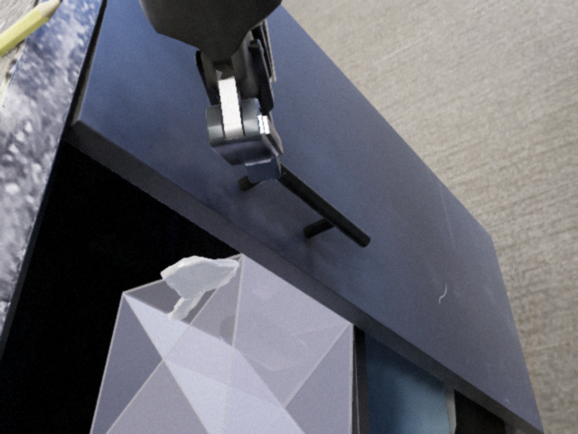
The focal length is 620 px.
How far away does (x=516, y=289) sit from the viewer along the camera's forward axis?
3.343 ft

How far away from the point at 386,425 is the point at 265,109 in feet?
2.10

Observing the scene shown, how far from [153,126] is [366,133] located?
35.4 centimetres

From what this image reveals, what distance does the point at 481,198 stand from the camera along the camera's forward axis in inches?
45.03

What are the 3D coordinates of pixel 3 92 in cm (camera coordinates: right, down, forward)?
(-13.8, -6.0, 29.8)

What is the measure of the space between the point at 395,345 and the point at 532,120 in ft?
2.46

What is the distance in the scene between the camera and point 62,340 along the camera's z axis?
0.89m

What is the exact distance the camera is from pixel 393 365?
90.7cm

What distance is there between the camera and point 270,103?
13.70 inches

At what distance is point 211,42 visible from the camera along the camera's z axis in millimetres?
292

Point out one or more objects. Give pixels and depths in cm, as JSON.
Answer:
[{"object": "yellow pencil", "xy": [35, 17], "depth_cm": 29.9}, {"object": "white translucent flake", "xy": [192, 287], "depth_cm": 49.3}]

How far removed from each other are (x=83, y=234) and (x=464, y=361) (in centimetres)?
48.3

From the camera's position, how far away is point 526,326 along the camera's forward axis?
3.212ft

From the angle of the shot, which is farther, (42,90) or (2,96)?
(42,90)

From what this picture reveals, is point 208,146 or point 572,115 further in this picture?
point 572,115

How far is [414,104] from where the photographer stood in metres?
1.37

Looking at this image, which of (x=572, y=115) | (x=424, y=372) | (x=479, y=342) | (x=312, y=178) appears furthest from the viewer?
(x=572, y=115)

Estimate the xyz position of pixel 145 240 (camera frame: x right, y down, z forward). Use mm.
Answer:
(-181, 30, 781)
